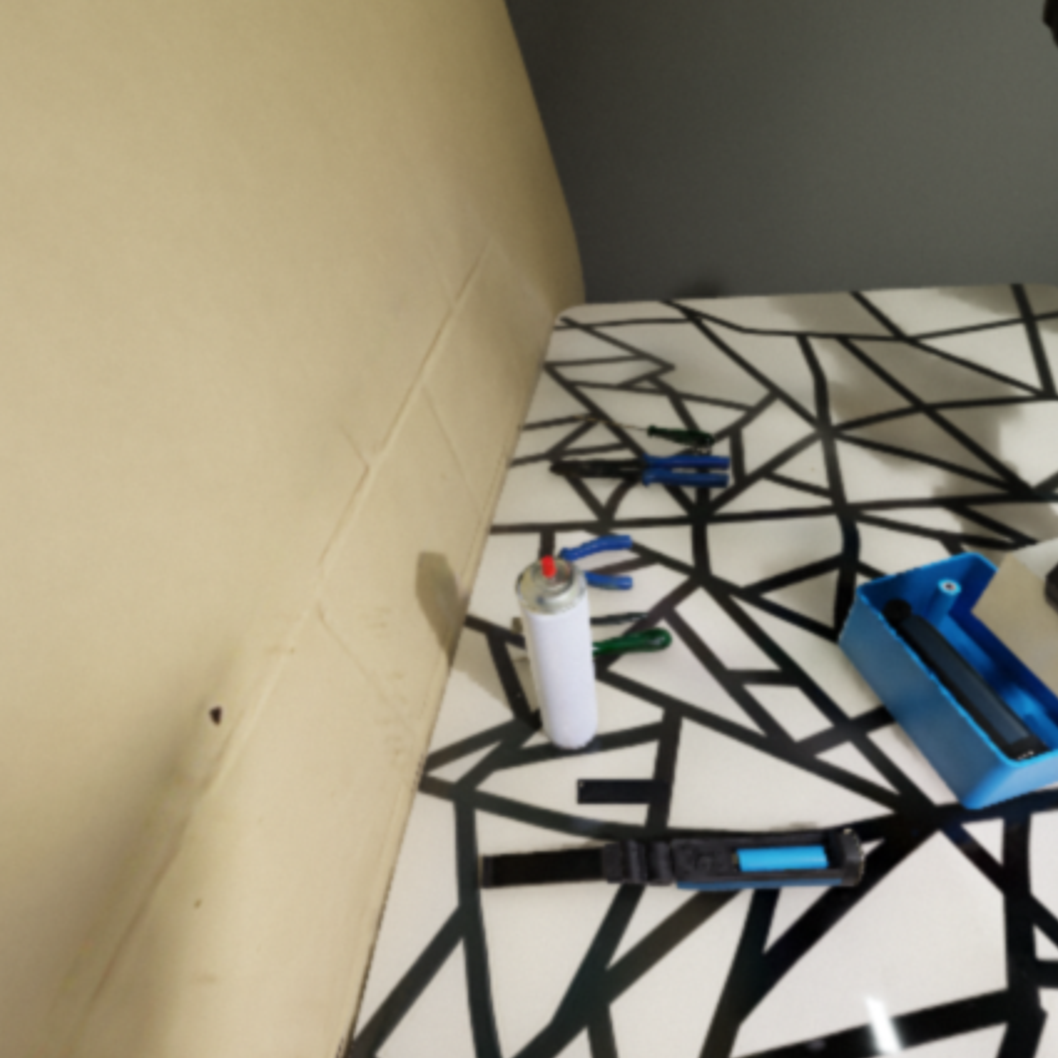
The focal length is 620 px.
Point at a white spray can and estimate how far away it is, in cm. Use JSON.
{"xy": [546, 603], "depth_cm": 44.2}
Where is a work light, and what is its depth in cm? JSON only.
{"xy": [571, 867], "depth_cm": 49.9}
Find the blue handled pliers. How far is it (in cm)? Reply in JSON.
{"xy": [670, 471], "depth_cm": 82.6}
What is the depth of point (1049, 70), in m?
1.741
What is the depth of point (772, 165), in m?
2.009
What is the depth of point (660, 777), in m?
0.561
